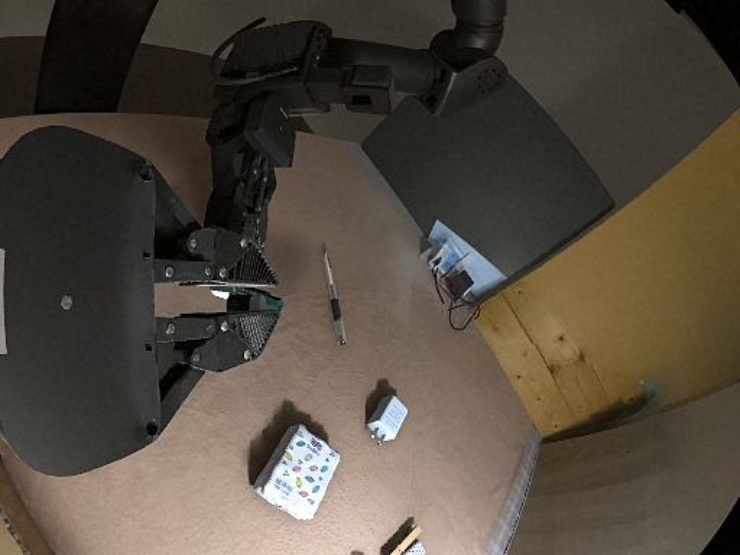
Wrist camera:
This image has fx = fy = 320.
How far away along the pointing direction is the white wall charger from the gripper fingertips? Round it. Don't use digits.

seven inches

How far are the tips of the gripper jaws from the wooden clothes peg? Round it. Don't use digits.

twelve inches

Determine the axial distance between the fingertips and the white tissue pack. Round it. Don't use digits.

three inches

The gripper should point straight at the white wall charger. How far must it move in each in-plane direction? Round it. Don't use digits.

right by three inches / down by six inches

Please report the distance between the fingertips and the gel pen seen at x=325, y=252. Round it. Don't use digits.

eleven inches

